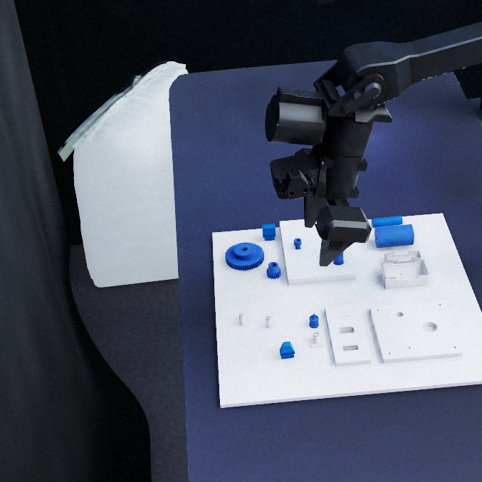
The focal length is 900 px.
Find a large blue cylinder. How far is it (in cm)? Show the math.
Location: (389, 238)
Endpoints: (374, 237), (414, 234)
Size in the image = √((414 − 374)² + (237 − 234)²) = 40 px
Real size ≈ 6.2 cm
Depth = focal length × real size / size in the image = 900 × 6.2 / 40 = 139.5 cm
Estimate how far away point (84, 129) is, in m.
2.471
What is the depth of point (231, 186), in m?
1.602
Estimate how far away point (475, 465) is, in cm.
109.6
